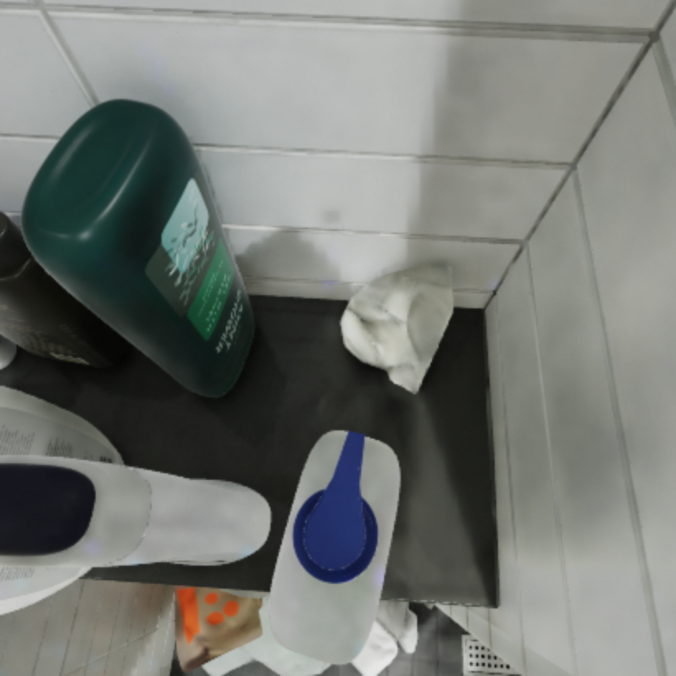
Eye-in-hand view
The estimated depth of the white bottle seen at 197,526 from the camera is 20.0 cm.
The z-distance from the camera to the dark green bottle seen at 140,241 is 20.0 cm.
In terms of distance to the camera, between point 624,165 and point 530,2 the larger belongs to point 624,165.
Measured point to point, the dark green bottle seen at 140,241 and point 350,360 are 22.5 cm apart.
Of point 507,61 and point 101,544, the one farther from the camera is point 507,61.
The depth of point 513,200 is 27.2 cm.
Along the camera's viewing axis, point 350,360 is 40.0 cm out.
